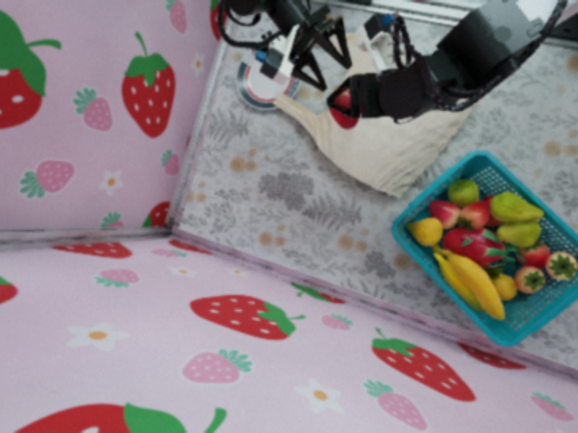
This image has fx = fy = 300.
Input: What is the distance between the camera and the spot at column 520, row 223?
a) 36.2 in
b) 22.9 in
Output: b) 22.9 in
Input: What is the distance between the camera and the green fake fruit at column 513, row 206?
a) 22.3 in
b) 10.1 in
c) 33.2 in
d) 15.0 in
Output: a) 22.3 in
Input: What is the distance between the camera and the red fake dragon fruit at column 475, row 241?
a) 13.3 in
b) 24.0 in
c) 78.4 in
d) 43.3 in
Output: b) 24.0 in
